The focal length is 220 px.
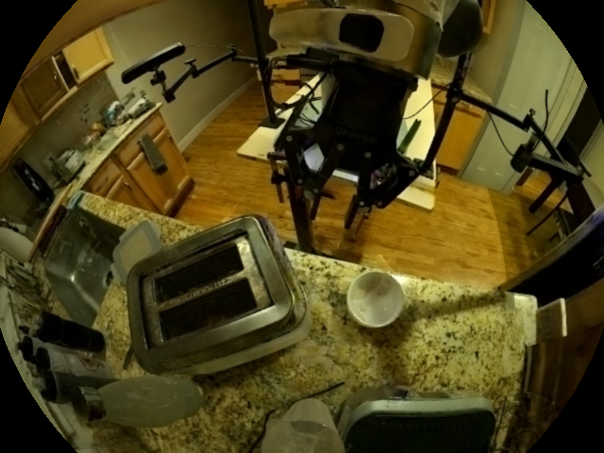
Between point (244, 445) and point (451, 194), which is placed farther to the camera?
point (451, 194)

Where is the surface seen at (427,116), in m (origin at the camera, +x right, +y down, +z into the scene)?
(0.578, -0.504, 0.804)

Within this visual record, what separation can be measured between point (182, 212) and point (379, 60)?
2.032 m

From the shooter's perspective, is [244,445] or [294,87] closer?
[244,445]

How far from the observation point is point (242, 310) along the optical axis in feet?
1.227

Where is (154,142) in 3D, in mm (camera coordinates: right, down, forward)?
(-1106, -625, 1303)

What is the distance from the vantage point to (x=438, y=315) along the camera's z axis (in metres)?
0.378

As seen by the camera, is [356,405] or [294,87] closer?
[356,405]

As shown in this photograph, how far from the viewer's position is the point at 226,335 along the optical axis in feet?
0.711

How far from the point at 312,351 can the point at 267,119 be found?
2.725 feet

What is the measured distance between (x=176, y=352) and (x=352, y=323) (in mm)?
318

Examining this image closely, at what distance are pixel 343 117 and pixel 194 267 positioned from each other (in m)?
0.291

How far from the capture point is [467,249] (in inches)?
54.21

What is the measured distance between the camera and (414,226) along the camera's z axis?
1537 millimetres

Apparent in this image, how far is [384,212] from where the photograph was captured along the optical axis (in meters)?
1.624

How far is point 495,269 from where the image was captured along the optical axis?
1.249 m

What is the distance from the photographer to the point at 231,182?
1.937 meters
